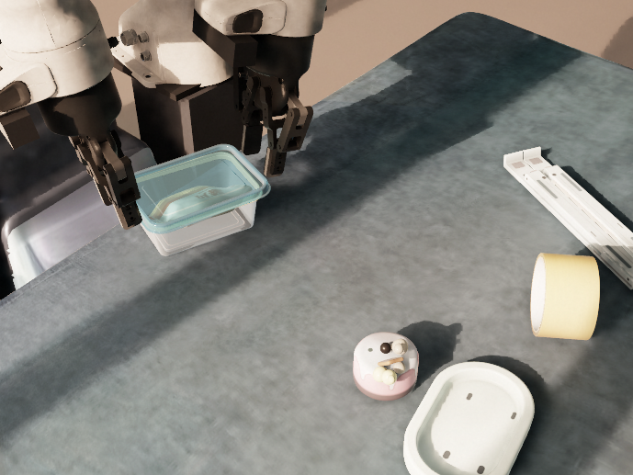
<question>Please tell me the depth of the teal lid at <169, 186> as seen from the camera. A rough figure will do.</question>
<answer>97 centimetres</answer>
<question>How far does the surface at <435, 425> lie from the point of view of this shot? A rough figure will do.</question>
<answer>82 centimetres</answer>
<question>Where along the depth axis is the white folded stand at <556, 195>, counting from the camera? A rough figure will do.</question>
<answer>109 centimetres</answer>
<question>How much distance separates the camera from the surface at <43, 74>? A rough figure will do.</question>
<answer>77 centimetres</answer>
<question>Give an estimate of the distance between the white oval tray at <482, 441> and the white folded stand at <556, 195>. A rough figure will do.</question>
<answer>40 centimetres</answer>
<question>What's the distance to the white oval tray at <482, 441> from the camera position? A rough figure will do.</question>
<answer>80 centimetres</answer>
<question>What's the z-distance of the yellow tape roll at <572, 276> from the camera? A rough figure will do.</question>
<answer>86 centimetres</answer>
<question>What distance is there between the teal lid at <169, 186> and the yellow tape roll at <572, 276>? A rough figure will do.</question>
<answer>45 centimetres</answer>
